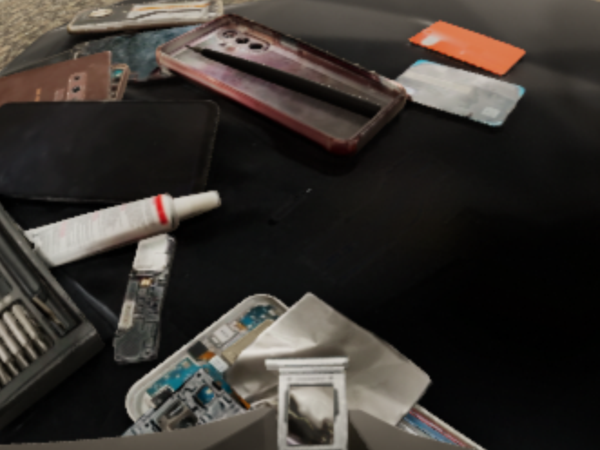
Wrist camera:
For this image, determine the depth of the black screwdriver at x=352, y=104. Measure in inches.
11.7

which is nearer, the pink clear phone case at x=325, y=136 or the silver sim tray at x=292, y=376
silver sim tray

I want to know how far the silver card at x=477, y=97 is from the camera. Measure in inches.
12.1

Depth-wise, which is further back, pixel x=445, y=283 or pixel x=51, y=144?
pixel x=51, y=144

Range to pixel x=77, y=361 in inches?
7.2

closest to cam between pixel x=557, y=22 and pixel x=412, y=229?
pixel x=412, y=229

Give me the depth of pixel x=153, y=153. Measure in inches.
10.4

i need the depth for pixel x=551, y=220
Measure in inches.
9.4

